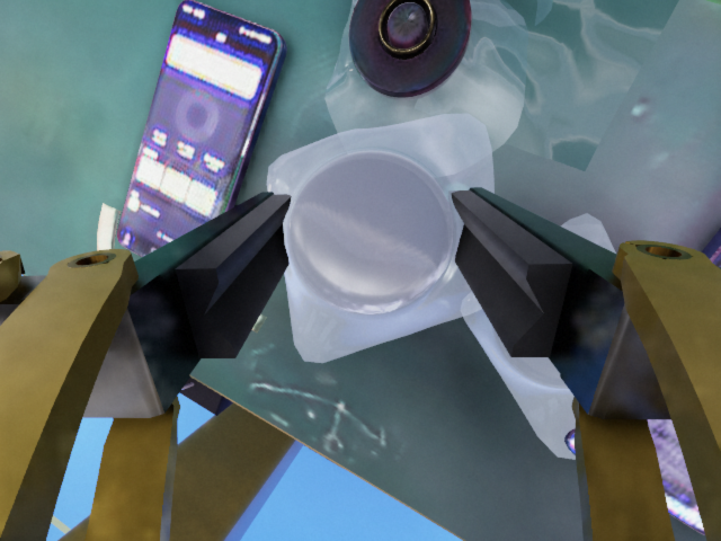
Sideways distance, fingertips to the phone at (179, 138)?
left: 11.6cm

Advance the TCP 20cm along its approach direction: would it remain short of the phone at (179, 138)? Return a boolean.
false

How should the TCP move vertically in its camera image, up or down, to point straight at the phone at (179, 138)?
up

